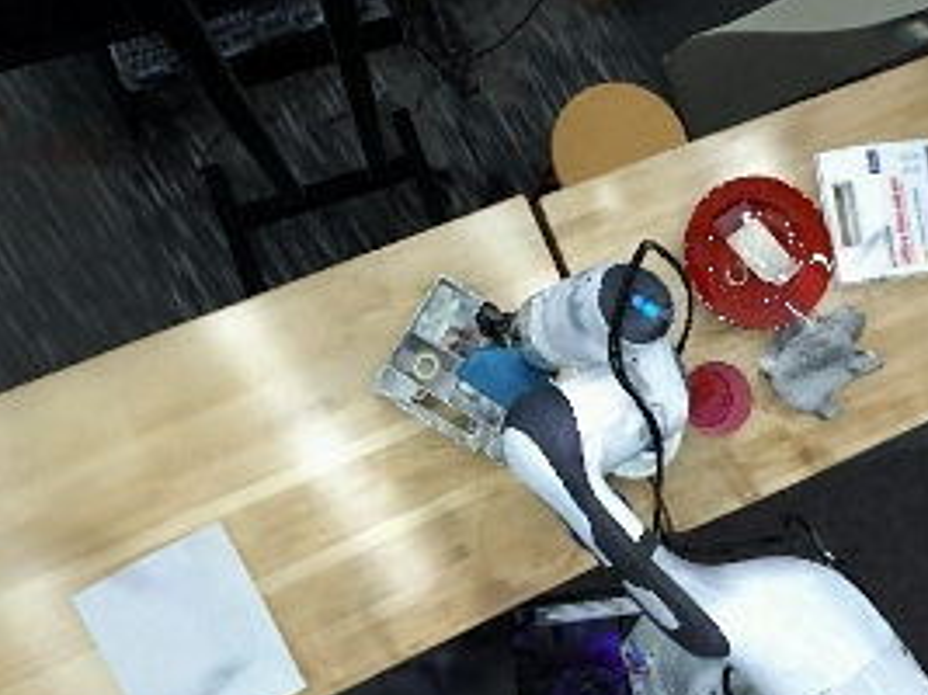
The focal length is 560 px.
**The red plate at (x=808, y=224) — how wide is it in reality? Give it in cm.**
25.5 centimeters

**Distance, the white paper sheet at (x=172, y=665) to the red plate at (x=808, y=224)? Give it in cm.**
120.6 centimeters

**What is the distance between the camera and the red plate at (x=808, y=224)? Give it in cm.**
93.0 centimeters

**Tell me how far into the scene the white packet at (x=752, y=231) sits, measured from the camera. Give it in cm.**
92.4 centimeters

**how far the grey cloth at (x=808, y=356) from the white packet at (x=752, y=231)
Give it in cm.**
22.5 centimeters

